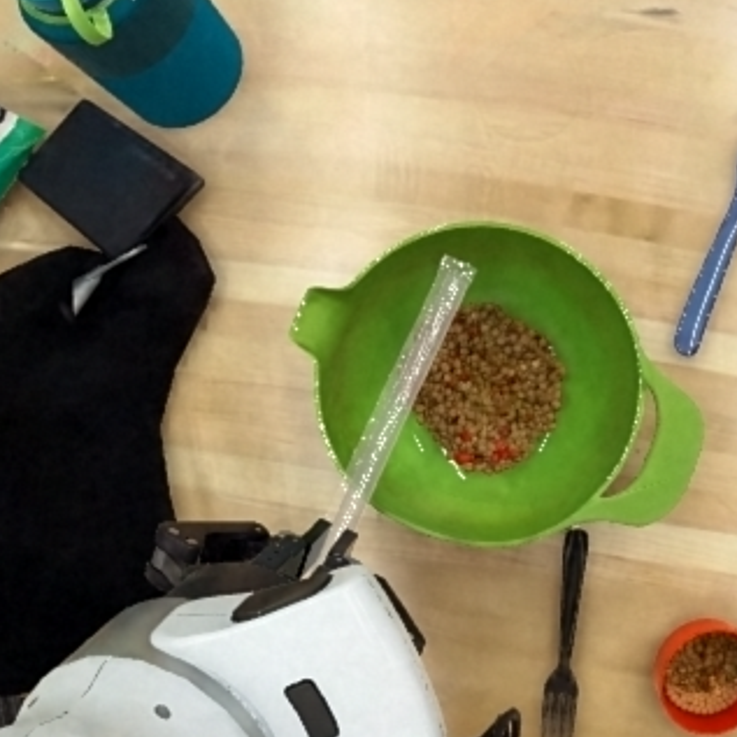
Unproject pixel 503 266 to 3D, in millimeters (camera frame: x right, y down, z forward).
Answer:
(84, -65, 578)

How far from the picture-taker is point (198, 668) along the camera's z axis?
0.257 metres

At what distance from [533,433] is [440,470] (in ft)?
0.212

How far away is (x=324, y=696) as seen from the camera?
25.8 cm

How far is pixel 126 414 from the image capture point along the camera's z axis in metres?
0.628

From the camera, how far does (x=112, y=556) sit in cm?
62.1

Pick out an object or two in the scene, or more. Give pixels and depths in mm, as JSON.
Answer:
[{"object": "lime green bowl", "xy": [373, 338], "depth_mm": 589}, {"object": "black wallet", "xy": [91, 196], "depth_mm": 633}, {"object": "black cloth", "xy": [77, 531], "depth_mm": 622}, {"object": "blue water bottle", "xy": [175, 45], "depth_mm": 536}]

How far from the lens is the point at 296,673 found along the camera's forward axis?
10.16 inches

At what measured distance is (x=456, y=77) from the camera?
2.050 feet

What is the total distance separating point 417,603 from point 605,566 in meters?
0.129

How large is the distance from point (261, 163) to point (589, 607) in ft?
1.245

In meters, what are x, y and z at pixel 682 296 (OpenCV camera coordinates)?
(0.207, -0.052, 0.592)

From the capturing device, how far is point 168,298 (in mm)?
632

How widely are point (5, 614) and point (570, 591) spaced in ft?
1.341

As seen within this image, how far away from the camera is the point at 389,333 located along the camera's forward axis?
0.595m
